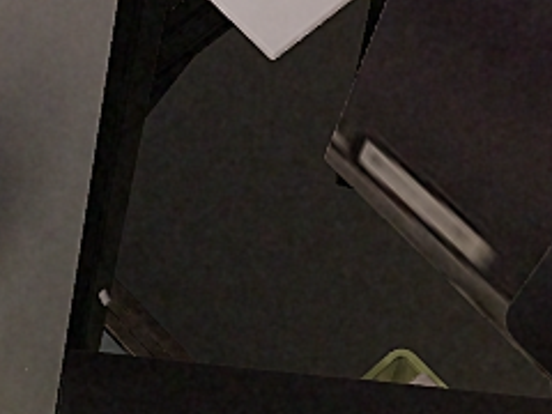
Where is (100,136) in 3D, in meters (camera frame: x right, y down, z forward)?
(-0.048, -0.019, 0.501)

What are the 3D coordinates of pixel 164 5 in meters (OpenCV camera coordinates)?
(-0.027, -0.048, 0.442)

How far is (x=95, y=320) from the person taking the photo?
0.62 meters

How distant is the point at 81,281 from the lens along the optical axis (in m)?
0.59

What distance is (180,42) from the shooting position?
1336mm

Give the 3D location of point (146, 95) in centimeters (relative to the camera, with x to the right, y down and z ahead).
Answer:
(-3.4, -2.9, 48.1)

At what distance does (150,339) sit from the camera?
1256 millimetres

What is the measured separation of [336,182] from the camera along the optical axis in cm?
216.0

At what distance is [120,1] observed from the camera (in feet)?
1.44

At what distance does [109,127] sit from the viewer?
0.50 metres

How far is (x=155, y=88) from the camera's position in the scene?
55.37 inches

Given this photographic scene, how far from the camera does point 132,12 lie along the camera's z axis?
43.5 cm
